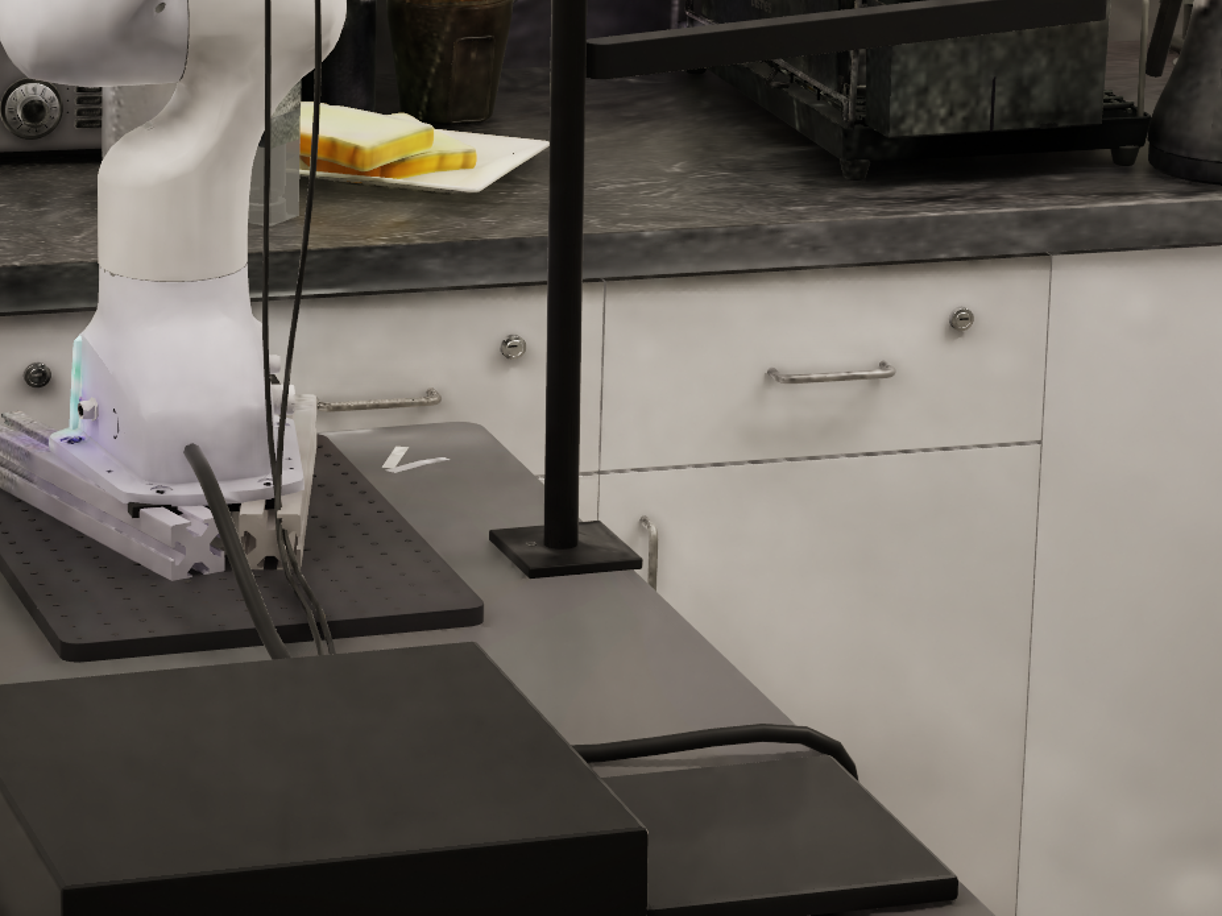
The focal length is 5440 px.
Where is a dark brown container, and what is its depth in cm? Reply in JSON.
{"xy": [439, 50], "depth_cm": 476.9}
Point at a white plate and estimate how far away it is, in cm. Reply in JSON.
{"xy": [504, 152], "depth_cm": 466.2}
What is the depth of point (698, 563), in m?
4.58
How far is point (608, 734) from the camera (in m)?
3.63
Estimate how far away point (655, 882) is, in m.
3.32
